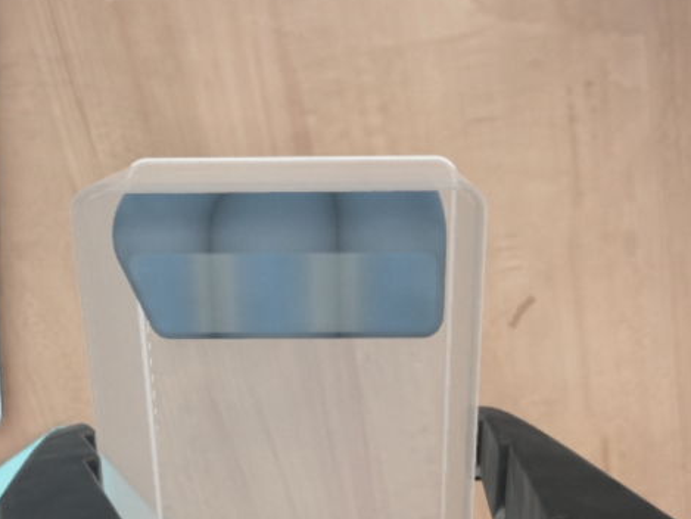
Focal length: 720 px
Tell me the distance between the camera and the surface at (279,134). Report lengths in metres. ~0.165 m.
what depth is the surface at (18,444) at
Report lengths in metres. ~0.186 m.
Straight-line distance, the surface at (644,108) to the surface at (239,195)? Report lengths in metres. ~0.104 m.
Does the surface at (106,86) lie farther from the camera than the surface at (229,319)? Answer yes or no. Yes.
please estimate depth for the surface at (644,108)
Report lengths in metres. ~0.164 m.
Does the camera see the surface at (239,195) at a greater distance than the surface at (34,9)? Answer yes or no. No.
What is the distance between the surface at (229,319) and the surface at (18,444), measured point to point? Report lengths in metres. ~0.114 m.
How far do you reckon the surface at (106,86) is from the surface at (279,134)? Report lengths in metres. ~0.040 m.
